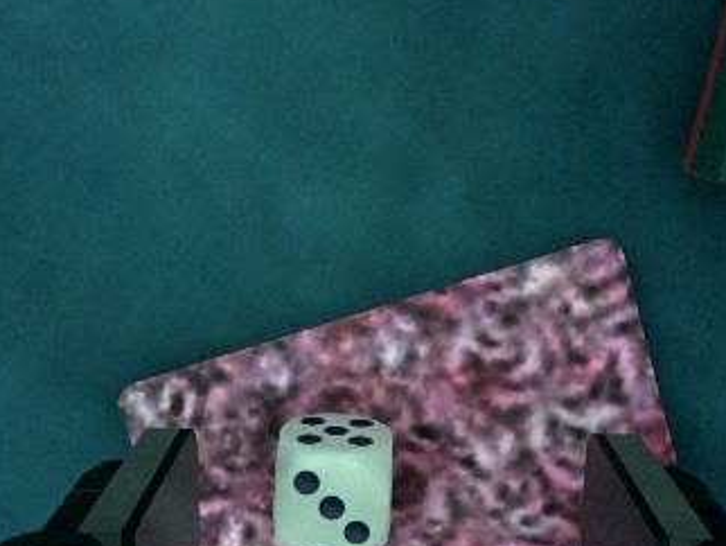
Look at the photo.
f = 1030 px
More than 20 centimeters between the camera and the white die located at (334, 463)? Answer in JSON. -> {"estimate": false}
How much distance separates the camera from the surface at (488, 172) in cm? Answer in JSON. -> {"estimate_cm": 16.2}
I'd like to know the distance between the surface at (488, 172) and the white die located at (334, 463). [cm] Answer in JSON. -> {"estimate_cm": 5.1}
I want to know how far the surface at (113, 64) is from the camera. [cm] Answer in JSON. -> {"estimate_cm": 15.9}
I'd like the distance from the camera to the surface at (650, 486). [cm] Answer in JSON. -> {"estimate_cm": 12.9}
